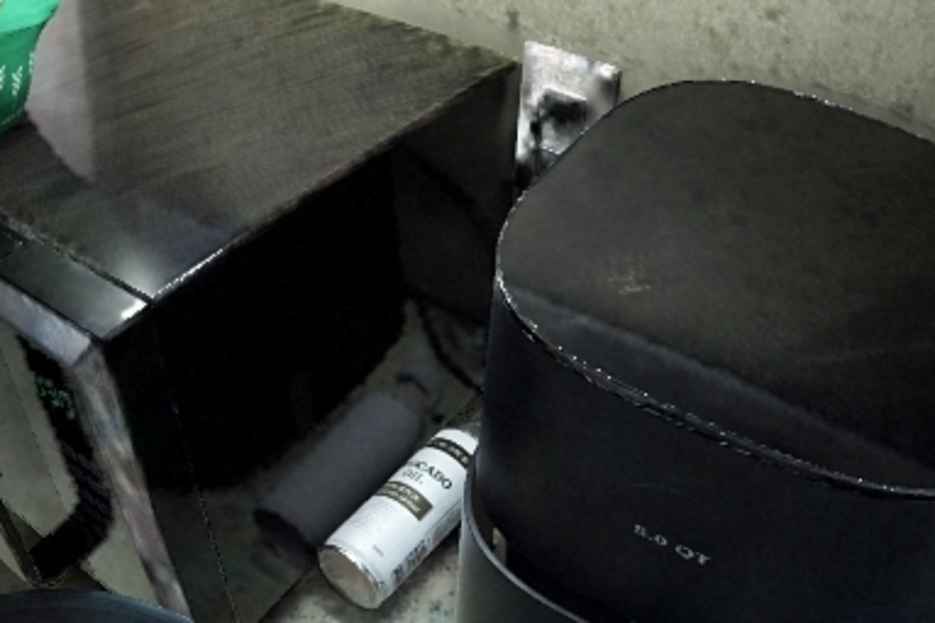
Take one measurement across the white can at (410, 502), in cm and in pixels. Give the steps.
Actual span ≈ 5.1 cm
Edge pixels: (388, 480), (444, 535)
Span in pixels = √((444 - 388)² + (535 - 480)²) = 78 px
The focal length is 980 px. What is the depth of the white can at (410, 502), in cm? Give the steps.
Depth = focal length × actual span / span in pixels = 980 × 5.1 / 78 = 64.1 cm
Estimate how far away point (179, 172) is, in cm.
44.8
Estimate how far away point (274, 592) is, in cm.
57.1
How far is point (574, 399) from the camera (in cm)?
37.5
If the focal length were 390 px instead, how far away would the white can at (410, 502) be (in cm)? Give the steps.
Depth = focal length × actual span / span in pixels = 390 × 5.1 / 78 = 25.5 cm
